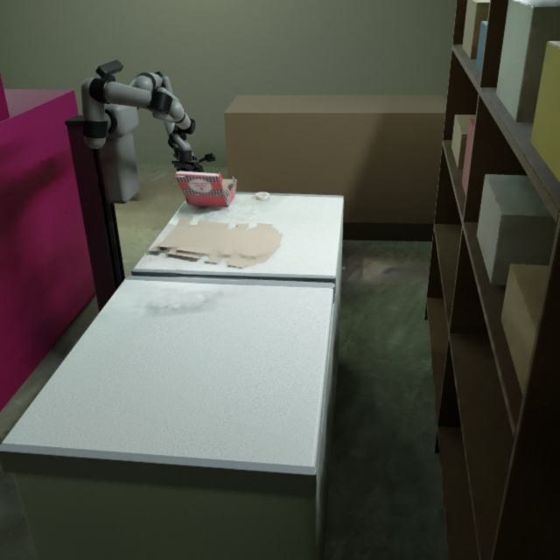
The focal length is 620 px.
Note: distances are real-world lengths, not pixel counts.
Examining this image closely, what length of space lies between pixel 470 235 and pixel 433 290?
1.435m

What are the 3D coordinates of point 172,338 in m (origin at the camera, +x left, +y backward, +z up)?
(0.301, -1.749, -0.164)

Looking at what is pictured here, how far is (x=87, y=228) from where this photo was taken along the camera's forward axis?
8.930ft

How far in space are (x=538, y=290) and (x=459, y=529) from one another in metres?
1.047

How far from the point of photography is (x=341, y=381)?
9.715 ft

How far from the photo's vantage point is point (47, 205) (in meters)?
3.161

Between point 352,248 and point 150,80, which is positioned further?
point 352,248

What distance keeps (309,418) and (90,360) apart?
2.045 feet

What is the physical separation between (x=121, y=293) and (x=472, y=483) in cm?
118.1

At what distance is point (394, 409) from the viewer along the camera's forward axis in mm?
2770

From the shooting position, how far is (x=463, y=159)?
8.374 feet

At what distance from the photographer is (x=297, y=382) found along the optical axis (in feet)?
5.098

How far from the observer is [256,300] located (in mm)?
1934

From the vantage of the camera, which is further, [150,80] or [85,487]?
[150,80]

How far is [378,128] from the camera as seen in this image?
13.360ft

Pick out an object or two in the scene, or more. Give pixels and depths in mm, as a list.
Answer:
- cardboard blank (209, 233): 2415 mm
- white rectangular slab (225, 353): 1674 mm

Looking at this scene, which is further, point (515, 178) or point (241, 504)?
point (515, 178)

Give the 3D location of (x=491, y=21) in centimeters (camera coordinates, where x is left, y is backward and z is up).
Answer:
(-60.5, -177.9, 74.0)
